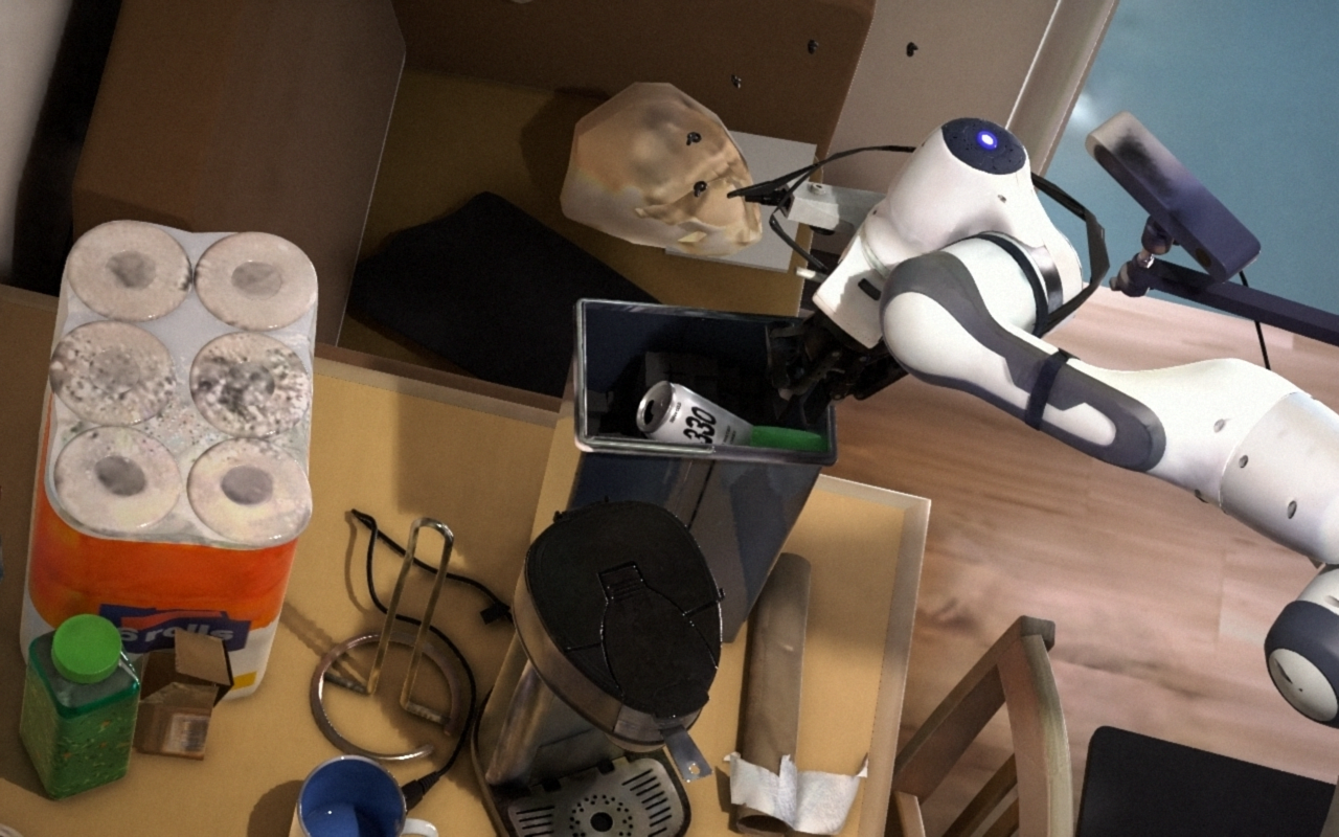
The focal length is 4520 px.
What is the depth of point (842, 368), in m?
3.741
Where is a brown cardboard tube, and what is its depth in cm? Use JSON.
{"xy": [767, 798], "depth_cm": 400.8}
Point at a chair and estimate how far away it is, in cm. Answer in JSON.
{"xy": [971, 705], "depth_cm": 419.8}
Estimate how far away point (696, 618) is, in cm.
378.5
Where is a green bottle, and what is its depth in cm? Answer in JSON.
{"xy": [81, 749], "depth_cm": 386.6}
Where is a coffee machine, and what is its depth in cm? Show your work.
Location: (603, 785)
Edges: (520, 796), (678, 796)
Size in the image = 678 - 520 = 158 px
Real size ≈ 14.2 cm
Depth = focal length * real size / size in the image = 4520 * 14.2 / 158 = 406.2 cm
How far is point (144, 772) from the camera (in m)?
3.967
